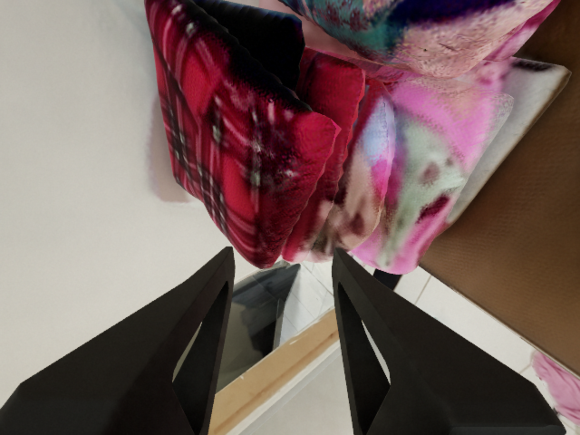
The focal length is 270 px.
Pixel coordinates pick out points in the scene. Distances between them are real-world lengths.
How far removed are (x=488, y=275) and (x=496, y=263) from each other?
0.046 feet

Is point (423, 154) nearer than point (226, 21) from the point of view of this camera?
No

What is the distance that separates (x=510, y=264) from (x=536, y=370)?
39.31 inches

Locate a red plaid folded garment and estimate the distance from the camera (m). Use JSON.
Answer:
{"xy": [228, 161], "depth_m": 0.143}

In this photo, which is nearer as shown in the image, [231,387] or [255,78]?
[255,78]

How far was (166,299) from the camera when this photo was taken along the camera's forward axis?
0.070 metres

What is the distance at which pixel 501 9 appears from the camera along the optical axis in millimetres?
82

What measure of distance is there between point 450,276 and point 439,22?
0.782 ft

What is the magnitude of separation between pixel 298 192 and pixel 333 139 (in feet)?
0.098

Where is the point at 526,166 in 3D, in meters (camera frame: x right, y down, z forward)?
(0.168, -0.036, 0.188)

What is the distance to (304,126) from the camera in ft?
0.338

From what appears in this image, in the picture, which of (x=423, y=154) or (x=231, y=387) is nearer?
(x=423, y=154)

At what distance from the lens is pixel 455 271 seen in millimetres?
256

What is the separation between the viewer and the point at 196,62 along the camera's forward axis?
13.0 cm

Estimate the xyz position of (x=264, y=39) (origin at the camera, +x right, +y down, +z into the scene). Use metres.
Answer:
(-0.011, -0.077, 0.115)

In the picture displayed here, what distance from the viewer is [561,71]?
0.145 m

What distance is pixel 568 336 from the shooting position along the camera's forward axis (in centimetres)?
20.3

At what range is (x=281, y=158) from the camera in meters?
0.113
